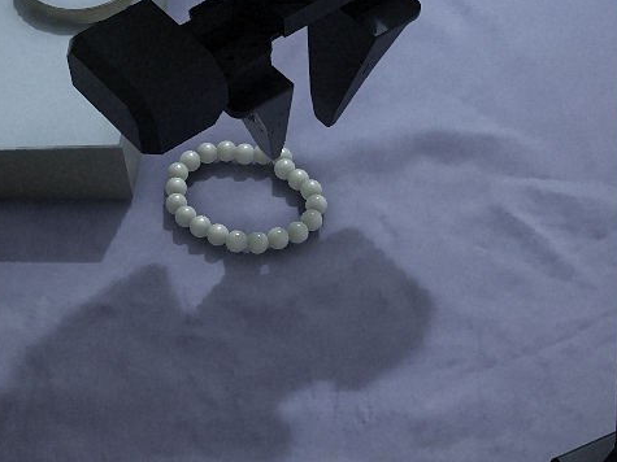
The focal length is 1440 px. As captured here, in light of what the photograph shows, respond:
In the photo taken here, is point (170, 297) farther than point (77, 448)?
Yes

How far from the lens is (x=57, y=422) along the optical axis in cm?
61.0

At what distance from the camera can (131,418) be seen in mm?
610

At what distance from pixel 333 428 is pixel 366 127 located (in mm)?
176

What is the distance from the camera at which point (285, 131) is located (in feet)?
2.06

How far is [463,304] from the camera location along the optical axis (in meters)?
0.64

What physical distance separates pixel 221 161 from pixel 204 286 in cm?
7.7

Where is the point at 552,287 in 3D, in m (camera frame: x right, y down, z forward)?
(0.110, 0.025, 0.649)

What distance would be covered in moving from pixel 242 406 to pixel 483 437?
4.03 inches

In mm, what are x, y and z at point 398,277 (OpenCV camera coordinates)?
(41, 21, 655)

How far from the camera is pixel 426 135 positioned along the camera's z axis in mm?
712

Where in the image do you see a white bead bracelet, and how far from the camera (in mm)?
[308, 187], 678 mm

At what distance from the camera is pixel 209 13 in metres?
0.58

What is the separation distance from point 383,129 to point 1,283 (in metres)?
0.20

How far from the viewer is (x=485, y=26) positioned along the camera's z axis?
0.76 meters

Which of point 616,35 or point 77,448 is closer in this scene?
point 77,448

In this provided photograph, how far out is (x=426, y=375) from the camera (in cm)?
62.0
